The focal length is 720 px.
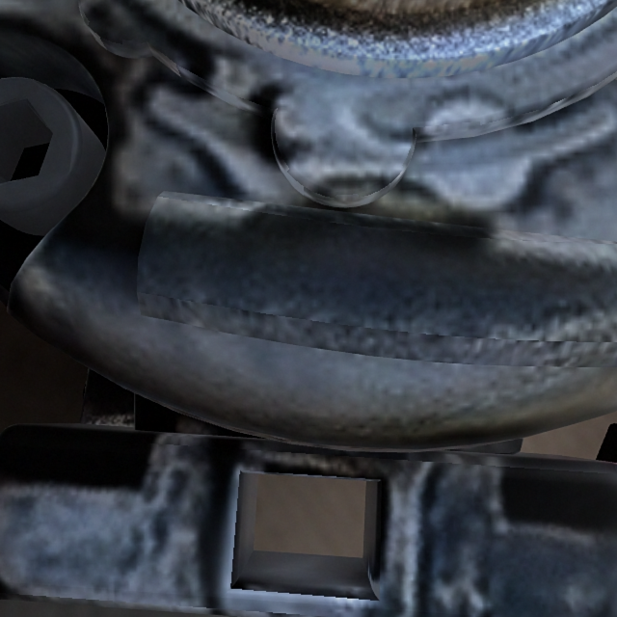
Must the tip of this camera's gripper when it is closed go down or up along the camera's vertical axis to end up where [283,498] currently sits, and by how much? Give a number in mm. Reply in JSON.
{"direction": "down", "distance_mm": 41}

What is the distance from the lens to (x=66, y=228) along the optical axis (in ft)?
0.194

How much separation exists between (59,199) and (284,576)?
2.01 inches

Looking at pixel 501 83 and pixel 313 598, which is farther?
pixel 313 598

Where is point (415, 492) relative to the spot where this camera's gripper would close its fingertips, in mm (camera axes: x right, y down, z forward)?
(15, 0, -32)

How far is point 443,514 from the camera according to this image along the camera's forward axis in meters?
0.081

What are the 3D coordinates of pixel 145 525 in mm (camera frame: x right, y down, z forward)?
(-18, 25, 81)

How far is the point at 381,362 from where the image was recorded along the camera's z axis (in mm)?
58

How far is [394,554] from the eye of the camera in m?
0.080

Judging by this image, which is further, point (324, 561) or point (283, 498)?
point (283, 498)

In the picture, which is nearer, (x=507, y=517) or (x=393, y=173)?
(x=393, y=173)

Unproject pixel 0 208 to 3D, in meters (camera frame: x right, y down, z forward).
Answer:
(-0.027, -0.009, 0.062)

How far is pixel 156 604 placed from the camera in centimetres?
8.0

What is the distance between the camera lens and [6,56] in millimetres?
66

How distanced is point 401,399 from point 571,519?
1.36 inches

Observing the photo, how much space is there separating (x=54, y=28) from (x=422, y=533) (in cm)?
6.3

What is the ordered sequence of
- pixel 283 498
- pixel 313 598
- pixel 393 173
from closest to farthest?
1. pixel 393 173
2. pixel 313 598
3. pixel 283 498

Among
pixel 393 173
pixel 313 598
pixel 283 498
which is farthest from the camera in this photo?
pixel 283 498

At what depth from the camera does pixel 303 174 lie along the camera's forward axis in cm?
5.7

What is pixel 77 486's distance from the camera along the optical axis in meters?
0.082

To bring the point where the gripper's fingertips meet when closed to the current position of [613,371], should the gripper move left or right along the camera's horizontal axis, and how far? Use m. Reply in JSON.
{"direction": "right", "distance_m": 0.029}

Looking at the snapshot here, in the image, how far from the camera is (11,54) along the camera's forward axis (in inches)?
2.59

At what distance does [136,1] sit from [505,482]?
6.2 centimetres

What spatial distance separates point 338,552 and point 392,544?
15.9 centimetres

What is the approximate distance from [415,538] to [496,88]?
49mm

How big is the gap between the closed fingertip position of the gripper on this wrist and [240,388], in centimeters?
5.6

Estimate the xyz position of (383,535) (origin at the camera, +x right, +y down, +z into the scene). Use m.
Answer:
(0.008, 0.025, 0.080)
